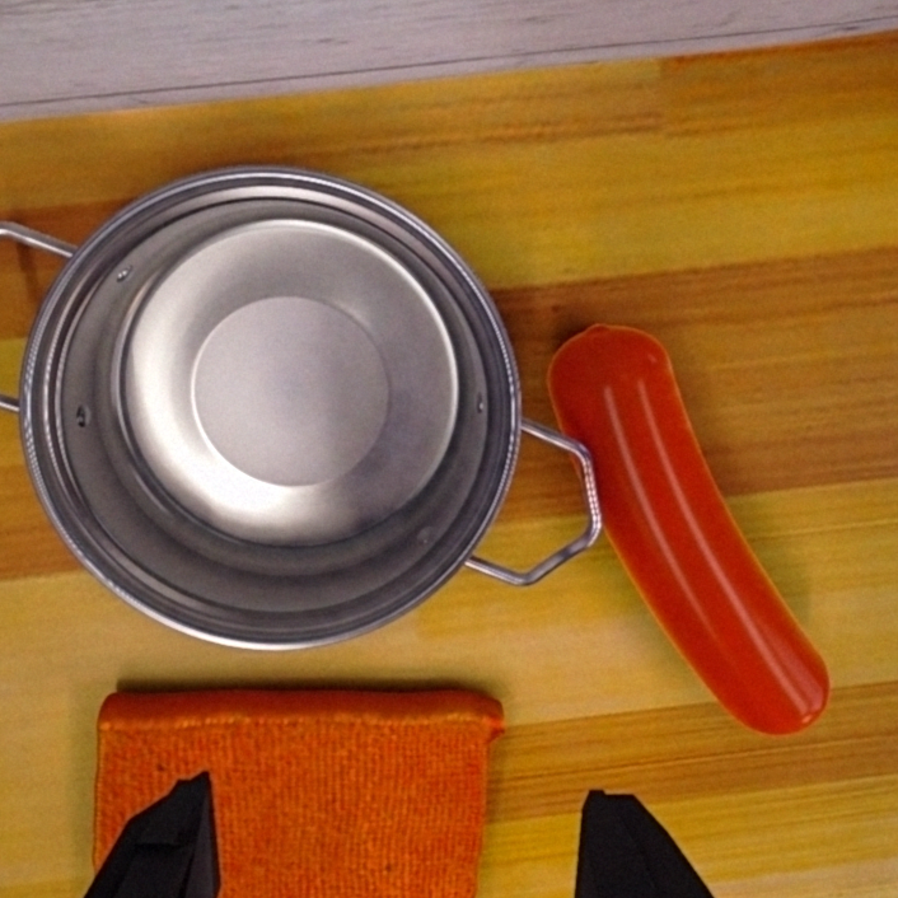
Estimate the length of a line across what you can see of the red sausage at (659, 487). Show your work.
Real span ~ 10.6 cm
Opposite edges: (580, 333), (785, 734)
Span in pixels = sqrt((785 - 580)**2 + (734 - 333)**2) = 450 px
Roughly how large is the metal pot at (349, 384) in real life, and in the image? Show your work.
Real span ~ 9.9 cm
Opposite edges: (29, 473), (506, 331)
Span in pixels = sqrt((506 - 29)**2 + (473 - 331)**2) = 498 px
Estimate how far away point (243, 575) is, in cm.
16.6
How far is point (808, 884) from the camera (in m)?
0.206
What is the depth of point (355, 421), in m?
0.169
